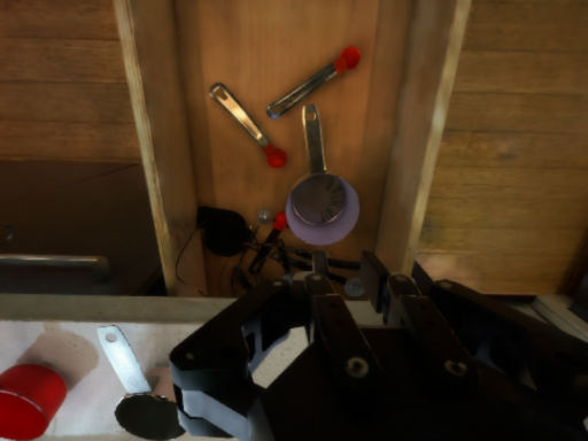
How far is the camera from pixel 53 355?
0.767 ft

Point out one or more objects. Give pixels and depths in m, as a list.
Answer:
- cabinet (13,184): 0.664 m
- medium measuring cup (149,396): 0.248 m
- red measuring spoon (323,75): 0.275 m

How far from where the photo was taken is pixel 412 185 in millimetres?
259

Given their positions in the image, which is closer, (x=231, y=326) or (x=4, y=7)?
(x=231, y=326)

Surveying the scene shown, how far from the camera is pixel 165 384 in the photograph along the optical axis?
0.715 ft

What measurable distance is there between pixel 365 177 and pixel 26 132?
137.4 cm

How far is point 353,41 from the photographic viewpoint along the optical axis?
274 mm

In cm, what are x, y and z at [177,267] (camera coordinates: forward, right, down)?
(28.6, -12.8, 5.1)

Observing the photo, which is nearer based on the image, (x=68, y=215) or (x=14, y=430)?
(x=14, y=430)

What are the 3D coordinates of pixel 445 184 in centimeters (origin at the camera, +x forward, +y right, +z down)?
(111.2, 64.4, -15.4)

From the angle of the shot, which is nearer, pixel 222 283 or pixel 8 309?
pixel 8 309

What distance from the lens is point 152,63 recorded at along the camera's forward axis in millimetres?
227

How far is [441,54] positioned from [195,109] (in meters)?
0.25

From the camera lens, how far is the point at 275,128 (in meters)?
0.30

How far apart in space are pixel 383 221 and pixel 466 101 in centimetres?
96.3

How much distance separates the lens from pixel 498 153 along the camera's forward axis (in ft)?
3.50

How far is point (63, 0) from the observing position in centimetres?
87.5

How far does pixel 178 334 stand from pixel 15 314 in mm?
143
